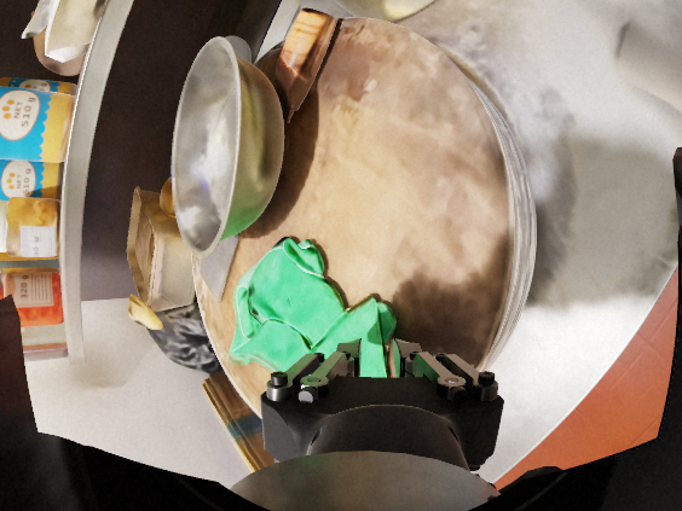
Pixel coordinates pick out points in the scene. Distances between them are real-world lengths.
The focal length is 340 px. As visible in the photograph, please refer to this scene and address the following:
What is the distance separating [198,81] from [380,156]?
0.230 metres

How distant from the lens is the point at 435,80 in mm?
201

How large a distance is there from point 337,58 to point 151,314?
1.611 ft

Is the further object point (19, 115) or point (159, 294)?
point (159, 294)

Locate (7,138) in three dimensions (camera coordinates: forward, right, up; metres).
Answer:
(0.233, -0.367, 0.125)

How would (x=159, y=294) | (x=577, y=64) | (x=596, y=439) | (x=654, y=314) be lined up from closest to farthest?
(x=577, y=64), (x=159, y=294), (x=654, y=314), (x=596, y=439)

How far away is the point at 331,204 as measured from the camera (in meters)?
0.270

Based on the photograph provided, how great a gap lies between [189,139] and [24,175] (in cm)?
27.2

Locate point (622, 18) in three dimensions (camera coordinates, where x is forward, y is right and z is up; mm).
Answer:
(162, 228, 191)

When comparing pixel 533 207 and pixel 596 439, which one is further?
pixel 596 439

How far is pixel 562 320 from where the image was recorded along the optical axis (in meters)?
0.225

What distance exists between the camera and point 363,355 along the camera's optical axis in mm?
243

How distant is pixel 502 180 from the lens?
0.580 ft

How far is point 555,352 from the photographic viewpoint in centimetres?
22.8

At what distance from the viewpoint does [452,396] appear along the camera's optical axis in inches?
4.34

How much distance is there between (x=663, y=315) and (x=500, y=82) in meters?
0.920

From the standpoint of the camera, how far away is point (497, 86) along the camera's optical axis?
250 mm
